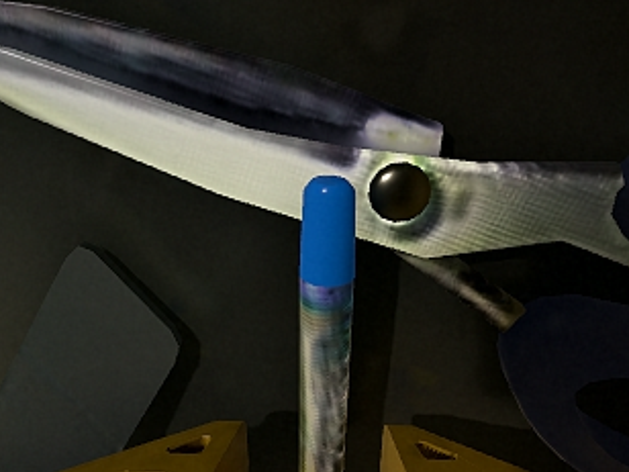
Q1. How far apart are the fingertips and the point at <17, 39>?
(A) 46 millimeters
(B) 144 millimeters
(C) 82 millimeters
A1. C

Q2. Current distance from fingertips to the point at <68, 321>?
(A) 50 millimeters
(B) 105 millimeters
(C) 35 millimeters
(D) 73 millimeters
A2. A

